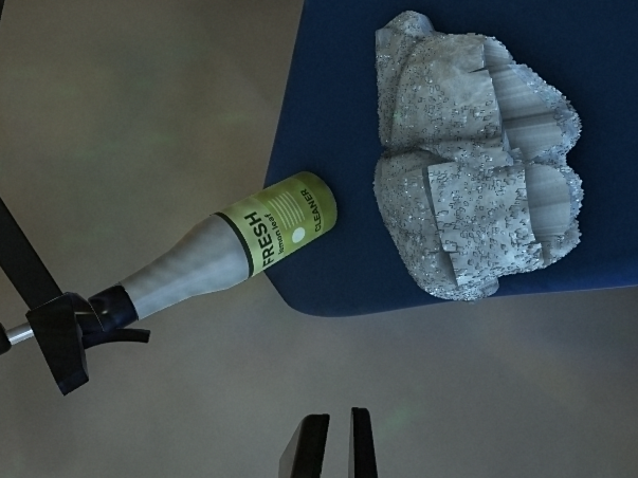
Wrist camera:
In the eye-in-hand camera, the up/down gap between the gripper's aim and the crumpled grey cloth seen at 459,172 is 3 centimetres up.
The distance from the fingertips to the surface at 598,2 is 22 centimetres.
For the fingertips to be even with the crumpled grey cloth seen at 459,172, the arm must advance 12 centimetres.
